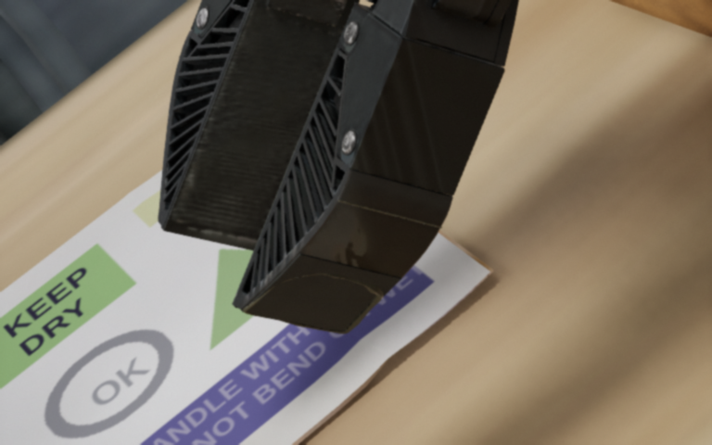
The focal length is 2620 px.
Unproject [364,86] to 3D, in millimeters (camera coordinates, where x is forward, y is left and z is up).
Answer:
(528, -2, 27)

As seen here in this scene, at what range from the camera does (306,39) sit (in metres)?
0.586

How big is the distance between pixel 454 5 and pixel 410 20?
10 mm

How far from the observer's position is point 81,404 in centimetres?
67.0

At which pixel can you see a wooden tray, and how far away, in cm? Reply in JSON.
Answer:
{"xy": [666, 3], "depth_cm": 68.9}

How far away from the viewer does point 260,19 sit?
0.580m

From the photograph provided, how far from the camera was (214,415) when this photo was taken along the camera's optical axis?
0.642 m

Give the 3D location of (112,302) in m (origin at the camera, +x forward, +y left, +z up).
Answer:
(0.701, 0.065, -0.021)

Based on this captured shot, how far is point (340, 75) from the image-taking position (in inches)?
21.36

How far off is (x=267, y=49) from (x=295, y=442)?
0.321ft

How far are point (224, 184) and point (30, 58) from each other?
0.806m

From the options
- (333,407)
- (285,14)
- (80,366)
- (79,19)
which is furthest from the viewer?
(79,19)

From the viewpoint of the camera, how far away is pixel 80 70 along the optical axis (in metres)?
1.371

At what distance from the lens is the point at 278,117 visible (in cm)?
59.1

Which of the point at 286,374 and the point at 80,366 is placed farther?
the point at 80,366

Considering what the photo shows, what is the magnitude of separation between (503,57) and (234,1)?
8.0cm

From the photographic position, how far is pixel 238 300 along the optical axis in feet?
1.813
